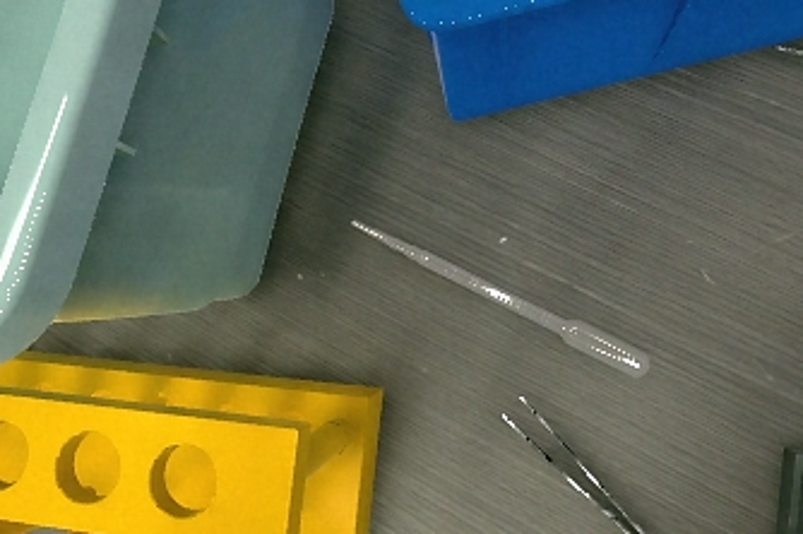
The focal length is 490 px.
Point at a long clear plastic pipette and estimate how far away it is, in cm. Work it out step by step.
Pixel: (616, 357)
Opposite edges: (353, 222), (648, 369)
Size in the image = sqrt((648 - 353)**2 + (369 - 222)**2) = 330 px
Actual size ~ 15.3 cm
Distance from the camera = focal length * actual size / size in the image = 490 * 15.3 / 330 = 22.7 cm
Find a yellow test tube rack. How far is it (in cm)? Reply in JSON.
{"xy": [109, 479], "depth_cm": 23.1}
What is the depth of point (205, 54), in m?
0.153
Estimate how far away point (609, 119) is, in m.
0.239
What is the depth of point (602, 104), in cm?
24.0
